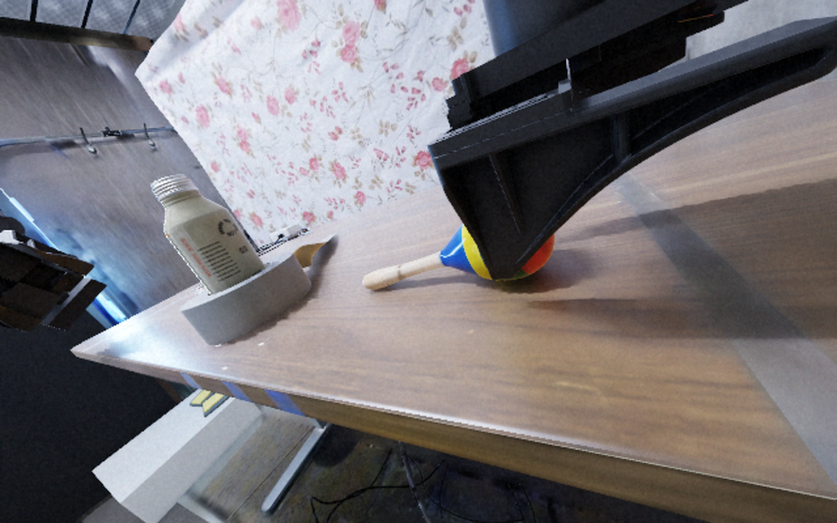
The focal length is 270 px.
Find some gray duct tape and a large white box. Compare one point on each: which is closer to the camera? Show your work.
Gray duct tape: at (211, 320), depth ≈ 28.0 cm
Large white box: at (207, 428), depth ≈ 135.7 cm
Compare the depths: 28.0 < 135.7
Closer: gray duct tape
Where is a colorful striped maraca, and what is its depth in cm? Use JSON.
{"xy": [467, 253], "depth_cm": 17.4}
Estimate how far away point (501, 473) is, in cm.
84.4
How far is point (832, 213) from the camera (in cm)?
12.9
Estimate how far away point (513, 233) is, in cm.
13.0
